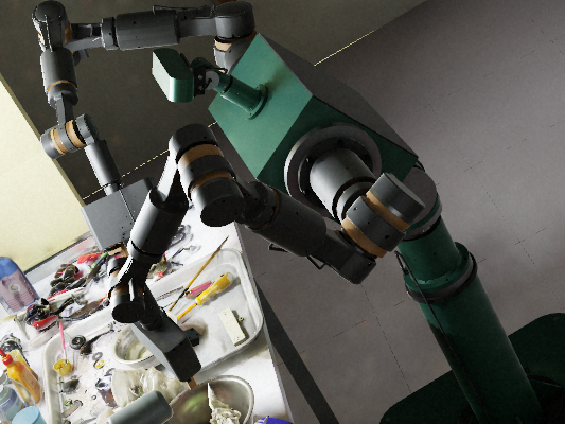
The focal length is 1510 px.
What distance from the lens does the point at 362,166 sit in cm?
242.3

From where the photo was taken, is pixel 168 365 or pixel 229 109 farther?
pixel 229 109

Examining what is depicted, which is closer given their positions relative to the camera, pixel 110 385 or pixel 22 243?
pixel 110 385

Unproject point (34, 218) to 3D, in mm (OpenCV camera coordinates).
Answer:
(-537, 15, 3265)

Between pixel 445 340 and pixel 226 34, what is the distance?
0.738 metres

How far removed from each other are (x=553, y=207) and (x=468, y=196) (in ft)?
0.965

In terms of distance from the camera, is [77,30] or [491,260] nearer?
[77,30]

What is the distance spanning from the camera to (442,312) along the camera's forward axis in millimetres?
2882

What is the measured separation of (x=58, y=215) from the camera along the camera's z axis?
10.757 feet

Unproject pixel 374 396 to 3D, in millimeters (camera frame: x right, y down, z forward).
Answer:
(230, 462, 3756)

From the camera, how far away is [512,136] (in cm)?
438.6

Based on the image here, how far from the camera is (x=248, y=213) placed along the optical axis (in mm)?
2148

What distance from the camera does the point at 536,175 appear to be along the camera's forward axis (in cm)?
418.5

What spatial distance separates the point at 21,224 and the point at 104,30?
52.8 cm

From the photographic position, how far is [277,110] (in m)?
2.557

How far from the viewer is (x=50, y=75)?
9.303 feet

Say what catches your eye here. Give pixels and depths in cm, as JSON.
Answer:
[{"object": "clear plastic bottle", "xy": [11, 395], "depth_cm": 264.8}, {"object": "blue bottle", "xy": [20, 295], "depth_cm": 316.5}, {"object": "yellow screwdriver", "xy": [219, 282], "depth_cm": 294.1}]

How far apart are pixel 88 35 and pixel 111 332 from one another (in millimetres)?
593
